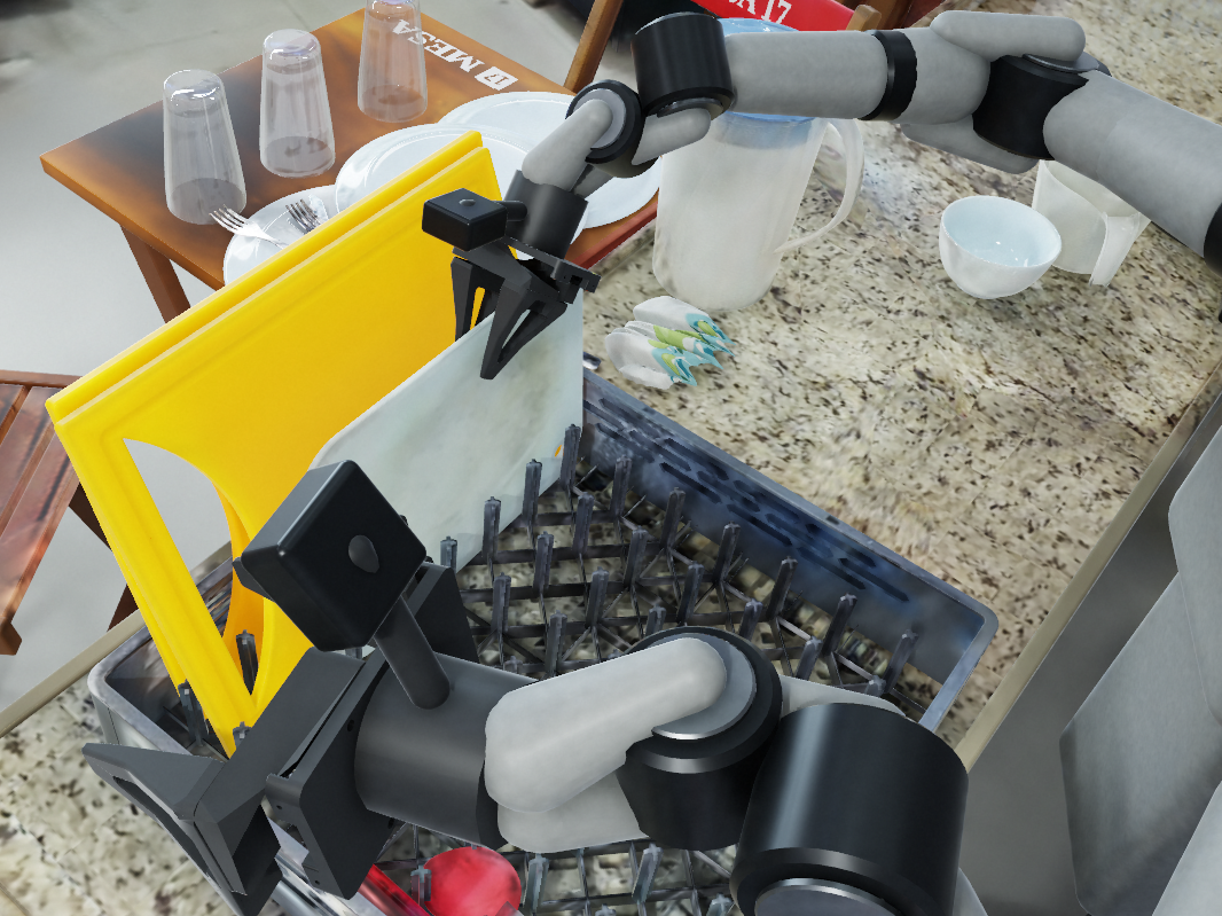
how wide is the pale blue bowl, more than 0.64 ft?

No

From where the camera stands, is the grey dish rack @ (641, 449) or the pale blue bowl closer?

The grey dish rack

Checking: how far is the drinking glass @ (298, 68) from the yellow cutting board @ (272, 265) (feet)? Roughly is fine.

2 ft

